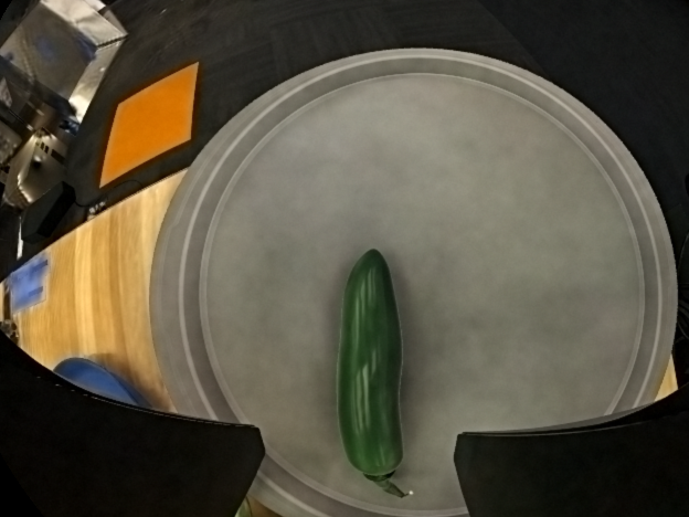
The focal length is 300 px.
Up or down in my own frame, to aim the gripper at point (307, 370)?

Down.

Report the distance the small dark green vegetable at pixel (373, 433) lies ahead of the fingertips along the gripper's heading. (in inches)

1.3 in.

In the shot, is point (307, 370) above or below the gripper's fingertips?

Above.

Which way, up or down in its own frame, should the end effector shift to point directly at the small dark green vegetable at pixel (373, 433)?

Down.

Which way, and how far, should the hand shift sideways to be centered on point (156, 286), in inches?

Left: 5.1 in.

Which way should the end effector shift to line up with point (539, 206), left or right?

Right.

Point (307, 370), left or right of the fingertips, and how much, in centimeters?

Left: 3.2 cm.

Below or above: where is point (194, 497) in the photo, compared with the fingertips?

Below.

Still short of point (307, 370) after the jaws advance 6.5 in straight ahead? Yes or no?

No.

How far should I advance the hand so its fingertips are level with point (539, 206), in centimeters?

10.7 cm.

